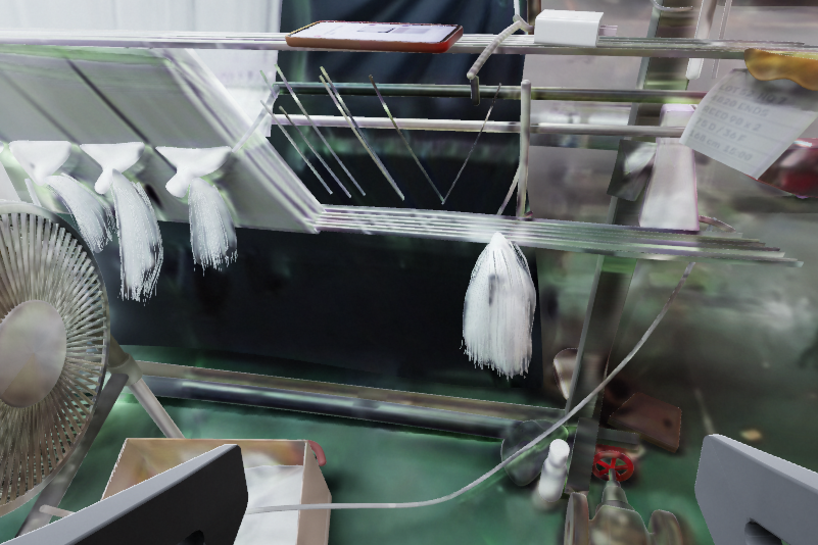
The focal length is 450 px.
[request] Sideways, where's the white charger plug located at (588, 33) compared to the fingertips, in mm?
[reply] right by 115 millimeters
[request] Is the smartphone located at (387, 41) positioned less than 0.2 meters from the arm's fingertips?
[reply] no
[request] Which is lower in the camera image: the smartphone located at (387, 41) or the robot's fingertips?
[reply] the robot's fingertips
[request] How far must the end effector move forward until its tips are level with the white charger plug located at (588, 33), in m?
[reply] 0.382 meters
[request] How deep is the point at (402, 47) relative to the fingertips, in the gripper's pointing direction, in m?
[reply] 0.383 meters
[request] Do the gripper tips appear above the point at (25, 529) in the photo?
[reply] yes
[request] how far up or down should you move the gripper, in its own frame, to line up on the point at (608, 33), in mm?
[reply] up by 152 millimeters
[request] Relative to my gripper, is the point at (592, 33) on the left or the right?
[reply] right
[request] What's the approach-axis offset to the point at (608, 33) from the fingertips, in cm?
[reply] 39.1 centimeters
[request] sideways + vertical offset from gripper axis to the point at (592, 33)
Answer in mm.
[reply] right by 119 millimeters and up by 150 millimeters
